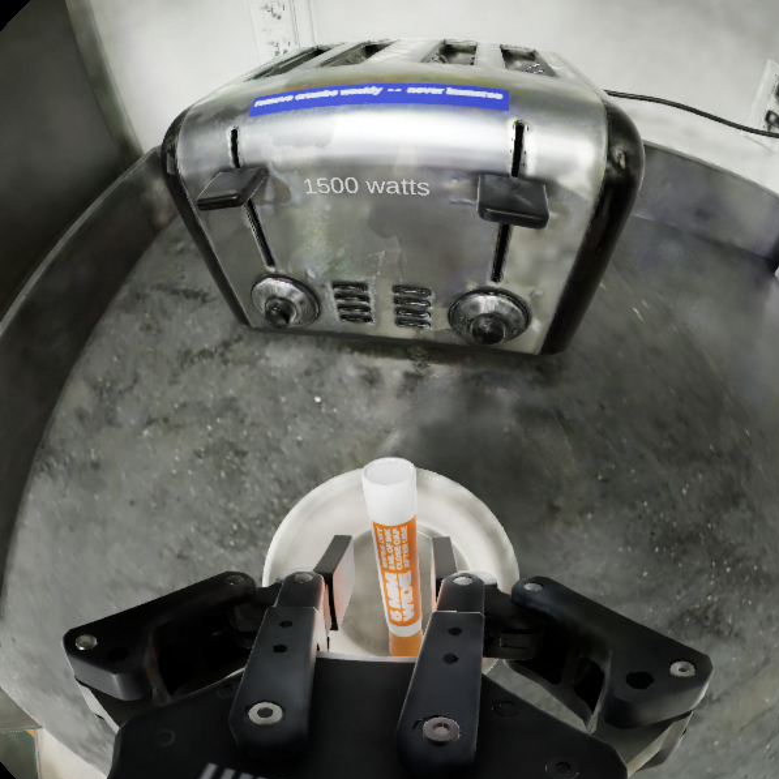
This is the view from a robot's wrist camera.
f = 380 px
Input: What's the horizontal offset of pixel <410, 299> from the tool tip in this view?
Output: Right by 0.5 centimetres.
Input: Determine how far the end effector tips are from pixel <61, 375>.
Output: 38.9 centimetres.
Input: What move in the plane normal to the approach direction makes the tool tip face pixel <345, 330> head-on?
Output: Left by 4.3 centimetres, up by 11.3 centimetres.
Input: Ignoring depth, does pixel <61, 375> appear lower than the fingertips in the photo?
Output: No.
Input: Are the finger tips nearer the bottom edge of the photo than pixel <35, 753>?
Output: No.
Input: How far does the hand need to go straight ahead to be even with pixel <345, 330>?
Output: 13.2 centimetres.
